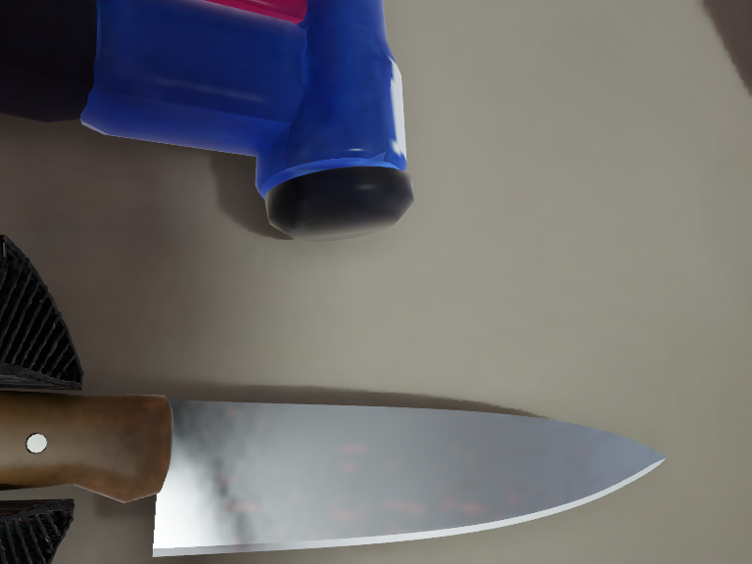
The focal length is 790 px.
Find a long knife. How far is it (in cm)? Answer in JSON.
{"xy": [90, 442], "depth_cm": 18.3}
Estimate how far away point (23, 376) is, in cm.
15.8
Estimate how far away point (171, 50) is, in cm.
21.0
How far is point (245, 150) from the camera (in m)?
0.24
